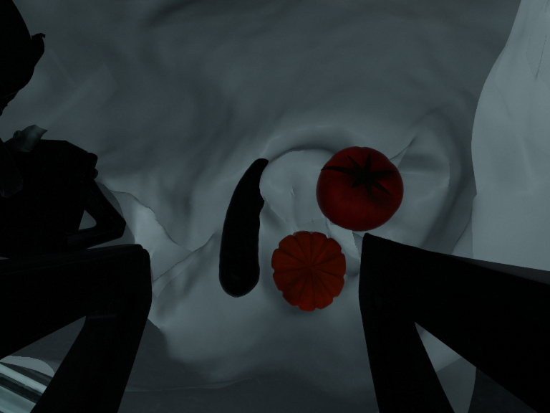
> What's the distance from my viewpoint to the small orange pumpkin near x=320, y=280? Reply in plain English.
The picture puts the small orange pumpkin near x=320, y=280 at a depth of 30.1 centimetres.
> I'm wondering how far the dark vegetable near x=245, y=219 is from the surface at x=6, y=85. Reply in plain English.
The surface at x=6, y=85 and the dark vegetable near x=245, y=219 sit about 23.4 centimetres from each other.
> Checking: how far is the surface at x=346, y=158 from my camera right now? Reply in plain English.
Along the camera's viewing axis, the surface at x=346, y=158 is 31.7 centimetres out.
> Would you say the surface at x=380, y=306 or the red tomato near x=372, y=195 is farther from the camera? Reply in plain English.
Comparing the red tomato near x=372, y=195 and the surface at x=380, y=306, the more distant object is the red tomato near x=372, y=195.
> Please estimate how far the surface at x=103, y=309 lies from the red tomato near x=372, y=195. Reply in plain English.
The distance separating the surface at x=103, y=309 and the red tomato near x=372, y=195 is roughly 26.1 centimetres.
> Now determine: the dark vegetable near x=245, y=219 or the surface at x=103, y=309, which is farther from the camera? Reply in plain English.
Between the dark vegetable near x=245, y=219 and the surface at x=103, y=309, the more distant from the lens is the dark vegetable near x=245, y=219.
